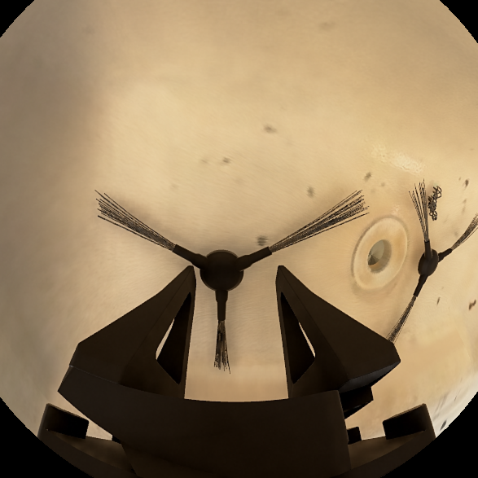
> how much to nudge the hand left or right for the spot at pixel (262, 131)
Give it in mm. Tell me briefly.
From here, 15 mm right.
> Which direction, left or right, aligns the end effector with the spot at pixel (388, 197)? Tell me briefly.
Right.
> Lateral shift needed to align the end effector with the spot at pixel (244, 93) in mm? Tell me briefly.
Approximately 5 mm right.
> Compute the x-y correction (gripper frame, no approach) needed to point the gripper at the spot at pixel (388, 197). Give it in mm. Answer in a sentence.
The gripper should go 113 mm right and 36 mm up.
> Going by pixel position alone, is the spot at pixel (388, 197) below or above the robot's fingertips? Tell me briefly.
In the 2D image, the spot at pixel (388, 197) is above the robot's fingertips.
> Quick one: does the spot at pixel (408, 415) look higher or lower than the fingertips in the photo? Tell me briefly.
The spot at pixel (408, 415) is lower in the photo.
